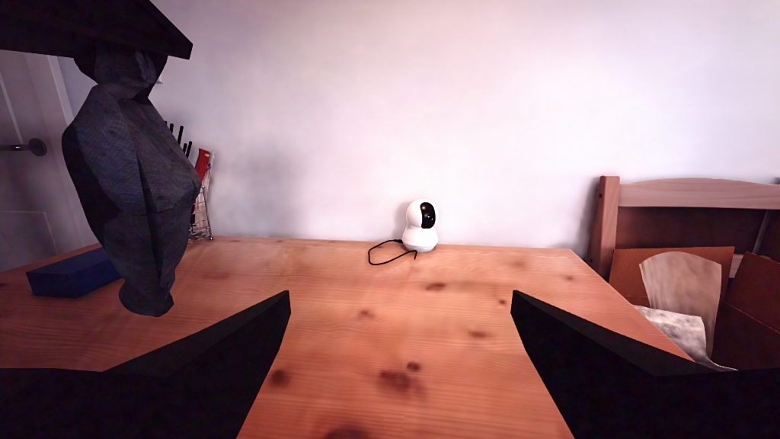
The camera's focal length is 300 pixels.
> Which is closest to the pincers, the surface at [377, 278] or the surface at [361, 349]?
The surface at [361, 349]
> I'm teleoperating. How do I nudge the gripper in its own frame to get to the surface at [134, 223]?
Left 6.2 inches, up 0.6 inches, forward 2.6 inches
